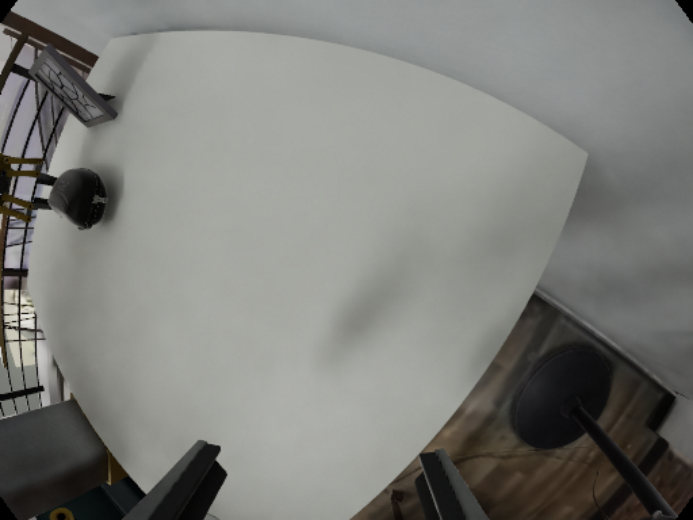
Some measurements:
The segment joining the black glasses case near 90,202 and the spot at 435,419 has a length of 15.3 in.
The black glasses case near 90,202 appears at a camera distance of 8.9 in.
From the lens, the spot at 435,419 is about 6.6 in away.
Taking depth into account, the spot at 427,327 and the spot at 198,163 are 9.0 in apart.
